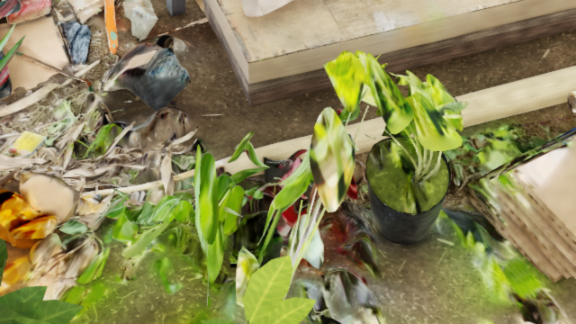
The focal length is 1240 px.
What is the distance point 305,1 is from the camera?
314.3 cm

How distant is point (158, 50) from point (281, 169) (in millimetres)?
474

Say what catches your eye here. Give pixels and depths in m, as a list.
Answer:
- orange strip (108, 22): 3.490 m
- translucent plastic bag (148, 19): 3.401 m
- crumpled packaging (157, 86): 3.146 m

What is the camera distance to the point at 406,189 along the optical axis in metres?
2.80

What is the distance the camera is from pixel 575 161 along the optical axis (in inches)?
111.55

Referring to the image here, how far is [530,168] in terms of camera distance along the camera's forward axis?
281.3 cm

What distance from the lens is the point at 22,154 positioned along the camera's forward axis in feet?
10.39

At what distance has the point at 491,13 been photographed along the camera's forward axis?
3.17 meters

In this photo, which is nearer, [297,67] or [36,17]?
[297,67]

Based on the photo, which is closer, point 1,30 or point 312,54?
point 312,54

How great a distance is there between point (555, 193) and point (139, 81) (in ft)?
3.60

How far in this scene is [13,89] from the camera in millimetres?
3343

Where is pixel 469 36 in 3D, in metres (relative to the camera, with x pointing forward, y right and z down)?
(3.226, 0.473, -0.327)

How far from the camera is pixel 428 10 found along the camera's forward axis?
3.13 metres

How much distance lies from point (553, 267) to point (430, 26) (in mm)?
694

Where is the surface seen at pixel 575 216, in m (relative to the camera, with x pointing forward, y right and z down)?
(2.730, 0.634, 0.120)

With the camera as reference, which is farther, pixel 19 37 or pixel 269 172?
pixel 19 37

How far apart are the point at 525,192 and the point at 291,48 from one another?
668mm
